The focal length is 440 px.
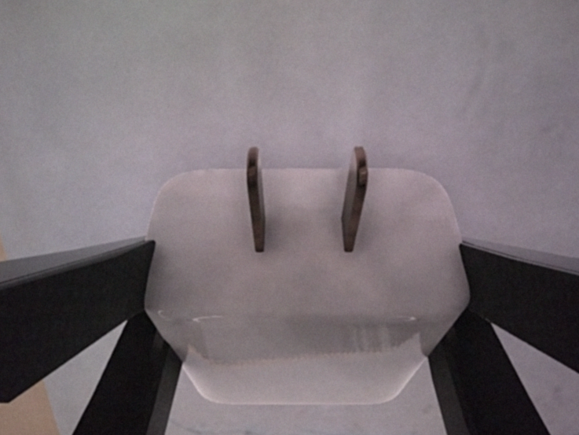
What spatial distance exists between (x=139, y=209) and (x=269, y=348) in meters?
0.087

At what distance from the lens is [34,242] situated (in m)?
0.147

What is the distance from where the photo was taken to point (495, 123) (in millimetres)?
117

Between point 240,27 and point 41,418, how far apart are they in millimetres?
202

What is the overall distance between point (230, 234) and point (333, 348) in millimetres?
23

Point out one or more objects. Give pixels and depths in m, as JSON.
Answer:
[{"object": "white usb charger plug", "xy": [307, 322], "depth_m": 0.058}]

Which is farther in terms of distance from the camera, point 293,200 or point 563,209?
point 563,209

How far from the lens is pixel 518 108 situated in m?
0.115

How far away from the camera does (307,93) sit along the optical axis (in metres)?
0.119

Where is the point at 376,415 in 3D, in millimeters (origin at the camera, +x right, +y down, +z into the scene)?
(32, 74, 164)

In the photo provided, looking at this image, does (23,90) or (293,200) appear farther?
(23,90)

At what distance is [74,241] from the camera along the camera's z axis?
14.5 centimetres

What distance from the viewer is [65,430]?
0.184 m

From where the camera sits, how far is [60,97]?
0.125m

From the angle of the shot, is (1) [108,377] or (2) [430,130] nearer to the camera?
(1) [108,377]

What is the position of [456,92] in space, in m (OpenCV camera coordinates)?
(0.044, -0.033, 0.115)

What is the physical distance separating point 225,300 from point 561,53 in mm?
105

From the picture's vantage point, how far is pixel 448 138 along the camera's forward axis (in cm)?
12.0
